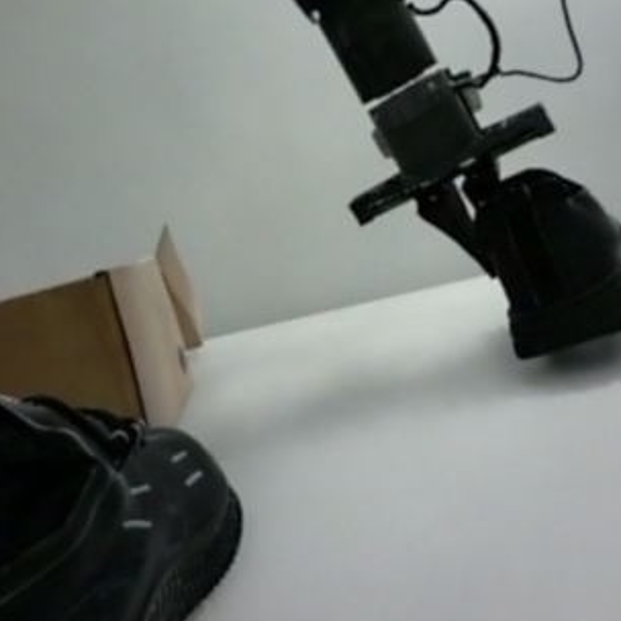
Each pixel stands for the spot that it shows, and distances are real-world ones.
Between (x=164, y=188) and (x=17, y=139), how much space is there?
23.4 cm

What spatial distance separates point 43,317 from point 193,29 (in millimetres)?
553

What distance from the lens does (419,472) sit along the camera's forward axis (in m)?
0.320

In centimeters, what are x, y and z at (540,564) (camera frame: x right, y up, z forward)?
(7.7, -8.2, 22.9)

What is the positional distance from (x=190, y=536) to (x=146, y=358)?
0.195 m

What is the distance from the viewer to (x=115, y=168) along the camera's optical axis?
0.869 meters

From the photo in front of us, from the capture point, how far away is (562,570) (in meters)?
0.223

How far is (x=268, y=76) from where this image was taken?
793 mm

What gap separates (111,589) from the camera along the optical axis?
185 millimetres

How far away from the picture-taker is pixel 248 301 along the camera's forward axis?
86.7 centimetres

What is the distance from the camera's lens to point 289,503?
1.077 ft

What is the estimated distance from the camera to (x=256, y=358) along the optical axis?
0.675m

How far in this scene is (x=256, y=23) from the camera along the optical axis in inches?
30.75

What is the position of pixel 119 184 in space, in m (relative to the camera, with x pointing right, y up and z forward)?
(-0.262, 0.178, 0.872)

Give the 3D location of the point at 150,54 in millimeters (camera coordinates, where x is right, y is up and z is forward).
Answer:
(-215, 347, 822)
